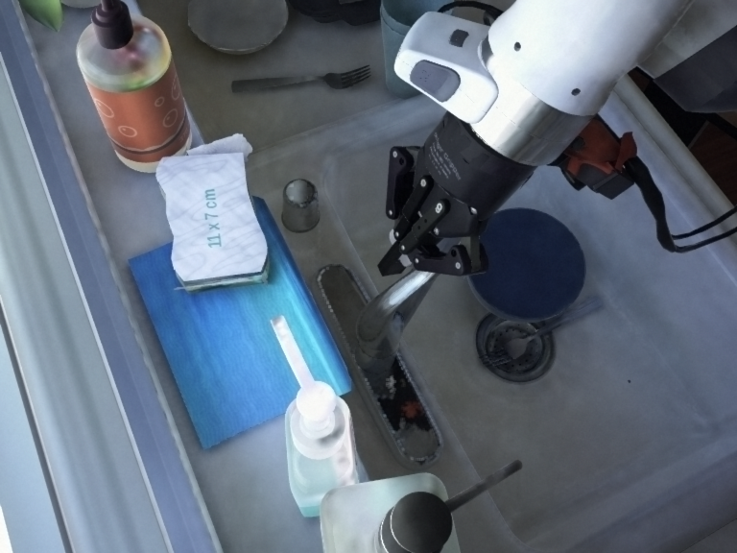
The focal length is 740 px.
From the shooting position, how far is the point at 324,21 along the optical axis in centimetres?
105.1

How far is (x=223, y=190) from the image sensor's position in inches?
22.78

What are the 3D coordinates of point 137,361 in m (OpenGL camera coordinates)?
(-0.149, -0.055, -0.478)

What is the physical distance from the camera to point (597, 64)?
42.3 centimetres

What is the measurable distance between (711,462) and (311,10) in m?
0.772

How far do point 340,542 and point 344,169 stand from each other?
665 millimetres

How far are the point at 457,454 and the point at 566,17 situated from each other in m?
0.494

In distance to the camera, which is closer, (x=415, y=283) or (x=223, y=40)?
(x=415, y=283)

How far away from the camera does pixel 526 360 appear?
3.531 feet

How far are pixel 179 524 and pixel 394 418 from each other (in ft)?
1.205

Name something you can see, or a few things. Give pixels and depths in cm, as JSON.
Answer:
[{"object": "orange soap bottle", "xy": [141, 90], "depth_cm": 52.1}, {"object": "shiny cylinder", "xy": [297, 202], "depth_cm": 84.2}, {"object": "window sash", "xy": [111, 324], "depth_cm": 48.9}, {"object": "faucet", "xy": [389, 324], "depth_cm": 69.6}, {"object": "sponge", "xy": [205, 188], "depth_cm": 57.7}]

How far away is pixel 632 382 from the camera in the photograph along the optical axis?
1.027m

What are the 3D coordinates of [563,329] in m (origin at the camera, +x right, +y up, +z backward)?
(0.282, -0.077, -1.065)

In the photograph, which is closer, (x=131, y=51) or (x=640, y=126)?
(x=131, y=51)

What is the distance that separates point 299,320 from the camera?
55.5 cm

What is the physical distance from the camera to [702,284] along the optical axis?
927mm

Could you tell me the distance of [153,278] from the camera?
56.2 cm

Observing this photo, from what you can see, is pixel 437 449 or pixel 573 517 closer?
pixel 437 449
